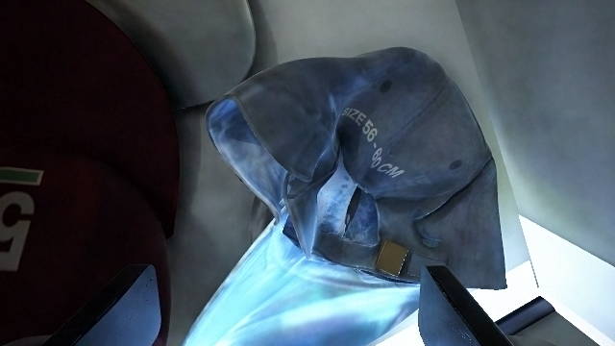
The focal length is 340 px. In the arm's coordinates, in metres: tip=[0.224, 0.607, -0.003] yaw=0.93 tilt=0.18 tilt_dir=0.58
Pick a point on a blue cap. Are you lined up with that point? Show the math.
Blue cap: at (389, 175)
Where the gripper would land: (277, 220)
Error right in the image ≈ 0.073 m
Error up in the image ≈ 0.003 m
Image right, in the arm's axes = (cos(yaw), sin(yaw)) = (cos(0.93), sin(0.93)) = (0.598, 0.802)
Image up, in the arm's axes = (-sin(yaw), cos(yaw)) = (-0.802, 0.598)
Move = error right × image right + error up × image up = 0.073 × (0.598, 0.802) + 0.003 × (-0.802, 0.598) = (0.041, 0.060) m
Goal = tip + move = (0.224, 0.607) + (0.041, 0.060) = (0.265, 0.667) m
Distance to move = √(0.041² + 0.060²) = 0.073 m
Lined up (within 0.02 m)? 0.073 ≥ 0.02, so no
